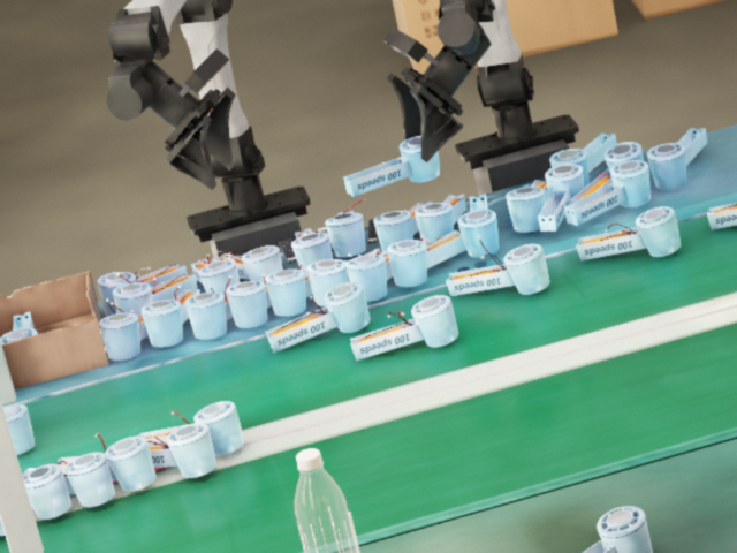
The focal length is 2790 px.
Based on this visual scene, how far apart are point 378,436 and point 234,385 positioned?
32.0 centimetres

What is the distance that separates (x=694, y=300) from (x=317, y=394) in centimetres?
55.0

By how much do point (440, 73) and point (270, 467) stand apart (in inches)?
31.08

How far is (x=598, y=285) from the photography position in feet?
13.304

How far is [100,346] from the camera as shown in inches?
162.49

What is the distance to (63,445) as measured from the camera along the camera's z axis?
3.931 meters

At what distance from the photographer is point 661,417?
3641 millimetres

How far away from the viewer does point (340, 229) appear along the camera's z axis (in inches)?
168.99

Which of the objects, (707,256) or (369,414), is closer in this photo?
(369,414)

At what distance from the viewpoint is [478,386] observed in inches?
150.52

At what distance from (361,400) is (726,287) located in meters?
0.550

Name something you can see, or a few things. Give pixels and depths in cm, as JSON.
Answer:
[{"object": "water bottle", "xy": [320, 508], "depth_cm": 332.6}, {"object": "handheld fan", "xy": [192, 442], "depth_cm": 371.3}]

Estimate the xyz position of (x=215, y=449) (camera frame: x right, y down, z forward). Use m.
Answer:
(-0.206, 0.234, 3.776)

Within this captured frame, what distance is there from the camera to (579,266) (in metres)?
4.127

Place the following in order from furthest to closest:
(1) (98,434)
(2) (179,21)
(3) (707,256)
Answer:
1. (2) (179,21)
2. (3) (707,256)
3. (1) (98,434)

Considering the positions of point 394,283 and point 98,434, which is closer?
point 98,434

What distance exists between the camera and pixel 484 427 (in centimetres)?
371.7

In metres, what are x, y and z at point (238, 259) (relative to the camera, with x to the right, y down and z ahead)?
(-0.201, -0.026, 4.343)
